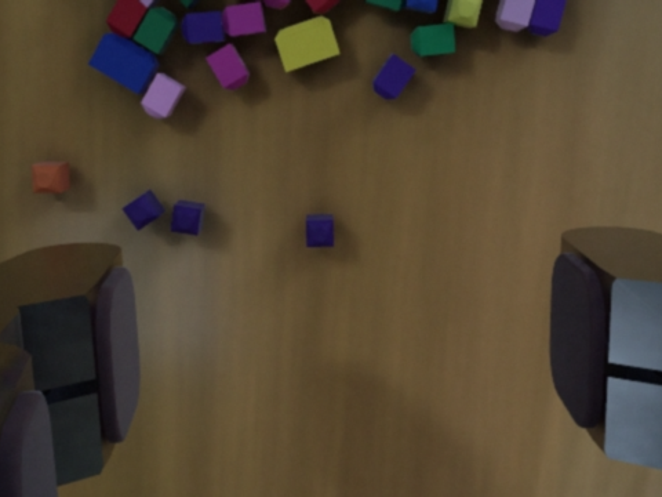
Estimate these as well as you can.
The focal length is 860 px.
Given the surface at (116, 490) and the loose magenta brick near (247, 15), the farther one from the lens is the surface at (116, 490).
The loose pink brick near (157, 94) lies at a distance from the surface at (153, 69) of about 0.8 cm.
The vector from the loose red brick near (134, 10) to the loose yellow brick near (301, 36) has a length of 4.7 cm.
The range from the camera to the surface at (84, 265) is 16.5 cm.
The surface at (480, 98) lies at roughly 25.2 cm from the camera.
A straight line from the loose blue brick near (116, 51) to the loose magenta brick near (247, 15) would be 3.8 cm long.
